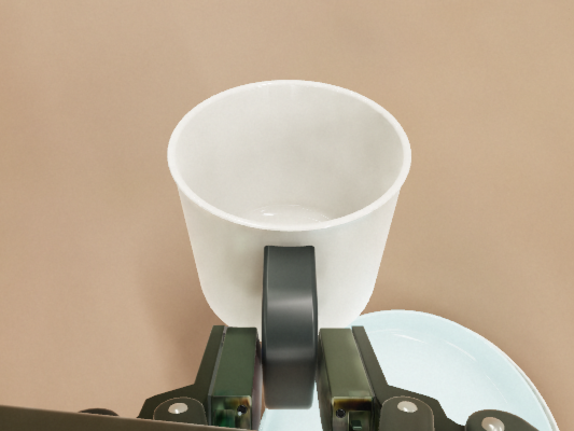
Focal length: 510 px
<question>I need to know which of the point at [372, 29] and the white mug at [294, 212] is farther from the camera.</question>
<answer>The point at [372, 29].</answer>
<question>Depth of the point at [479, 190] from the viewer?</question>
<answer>About 0.390 m.</answer>
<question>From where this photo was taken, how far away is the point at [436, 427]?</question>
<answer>About 0.121 m.</answer>
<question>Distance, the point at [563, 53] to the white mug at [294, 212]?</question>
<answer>About 0.322 m.</answer>
